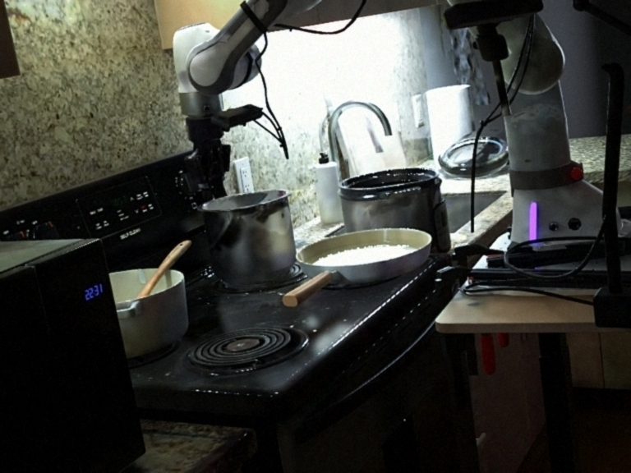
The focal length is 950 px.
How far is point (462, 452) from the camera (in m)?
2.079
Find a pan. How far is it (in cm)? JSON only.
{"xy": [407, 246], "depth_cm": 208.4}
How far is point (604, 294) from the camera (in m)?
1.404
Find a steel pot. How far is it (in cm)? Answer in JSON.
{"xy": [254, 231], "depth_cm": 199.1}
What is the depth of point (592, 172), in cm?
297.3
